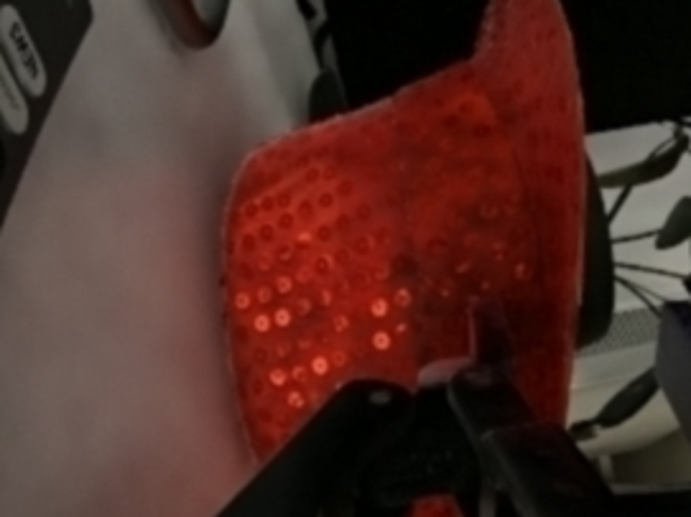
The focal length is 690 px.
Pixel (x=284, y=253) is how far from the camera? Round it.
=> 0.21 m.
What distance separates pixel (x=618, y=299) from the camera? Round it.
=> 1.24 m.
Which of pixel (x=164, y=136) and pixel (x=103, y=222) is the camera farther from?
=> Pixel (x=164, y=136).
